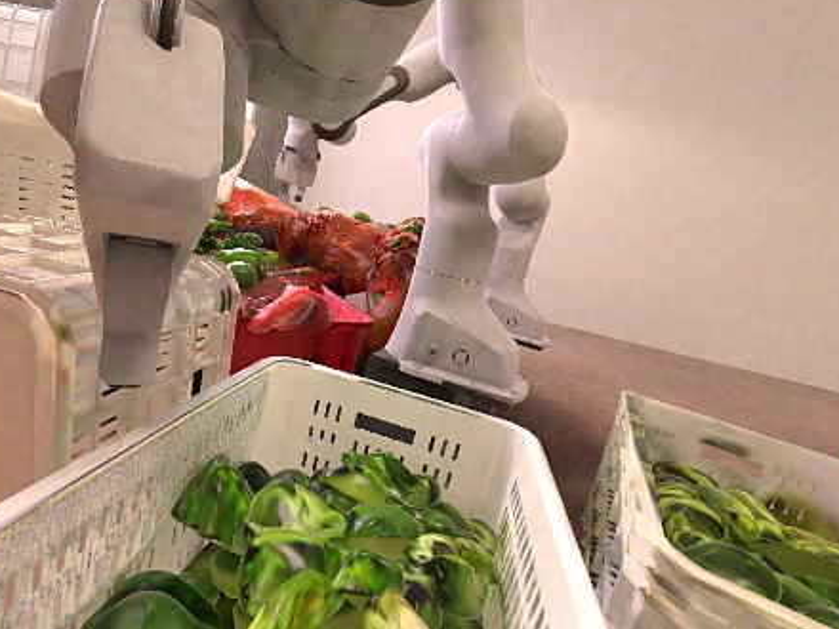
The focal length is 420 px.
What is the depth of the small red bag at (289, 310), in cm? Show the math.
Actual size ≈ 16.2 cm
Endpoints: (240, 310), (329, 310)
Size in pixels = 329 - 240 = 89 px
Depth = focal length × actual size / size in pixels = 420 × 16.2 / 89 = 76.4 cm
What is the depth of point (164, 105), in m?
0.116
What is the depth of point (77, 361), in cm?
35.8
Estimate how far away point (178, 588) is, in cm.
34.1
